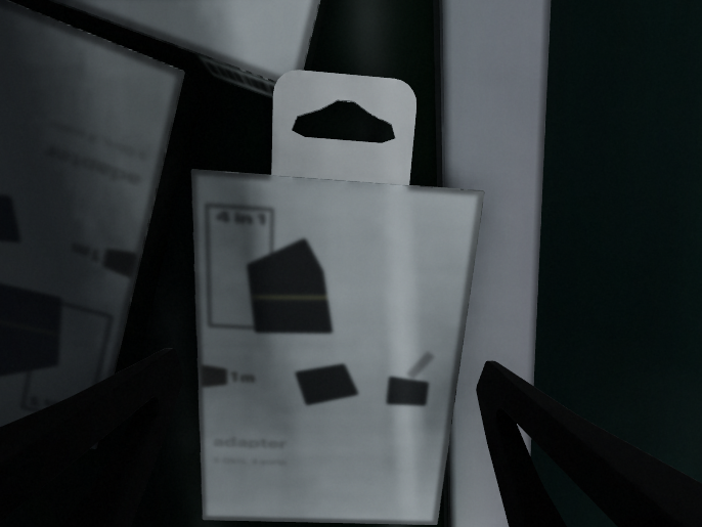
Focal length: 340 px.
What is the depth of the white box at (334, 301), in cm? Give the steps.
Actual span ≈ 16.1 cm
Edge pixels: (330, 522), (340, 73)
Span in the image = √((340 - 330)² + (522 - 73)²) = 449 px
Distance = focal length · actual span / span in the image = 340 · 16.1 / 449 = 12.2 cm
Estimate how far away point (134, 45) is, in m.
0.108
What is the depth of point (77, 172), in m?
0.102
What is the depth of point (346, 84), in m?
0.101
